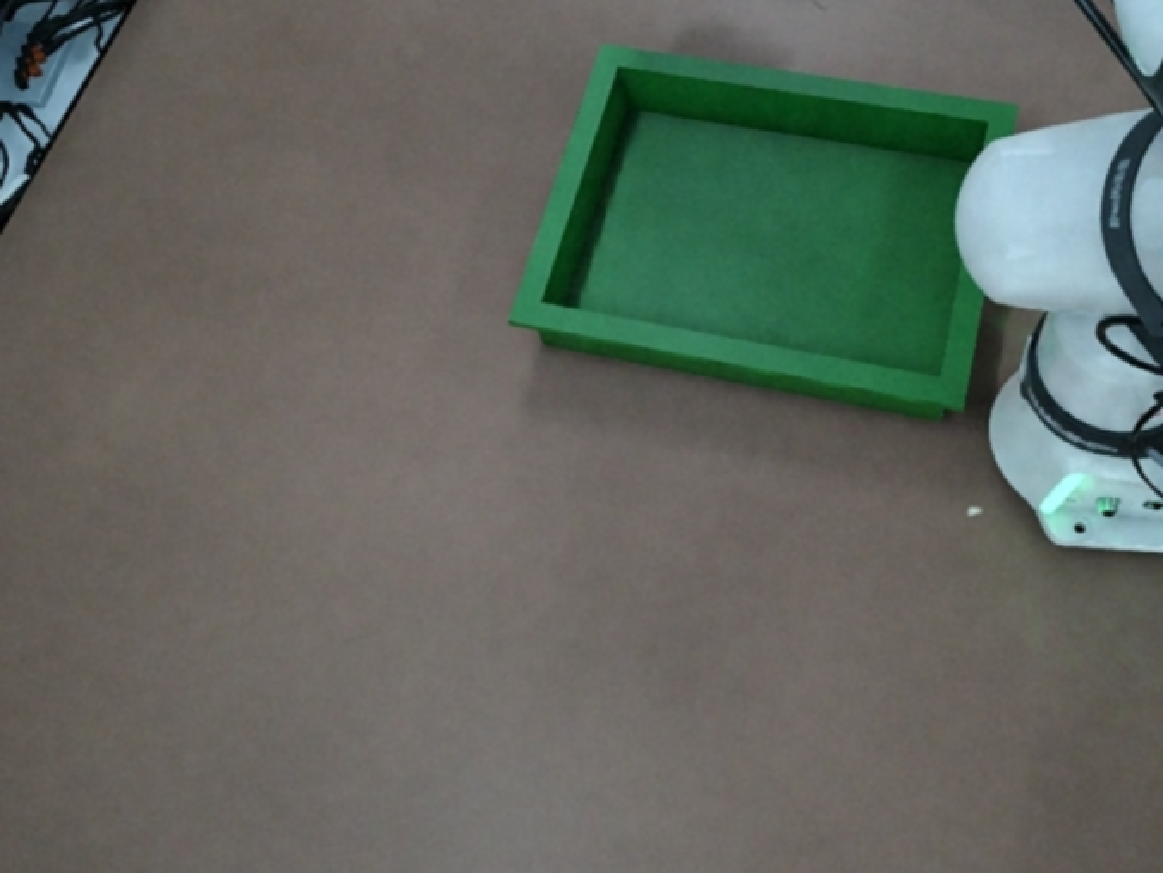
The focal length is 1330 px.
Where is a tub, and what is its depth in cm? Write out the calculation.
Location: (858, 246)
Edge pixels: (733, 381), (789, 70)
Size in the image = √((789 - 733)² + (381 - 70)²) = 316 px
Actual size ≈ 28.4 cm
Depth = focal length · actual size / size in the image = 1330 · 28.4 / 316 = 119.5 cm
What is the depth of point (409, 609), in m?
1.075
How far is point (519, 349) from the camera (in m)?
1.164
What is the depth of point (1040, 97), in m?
1.220
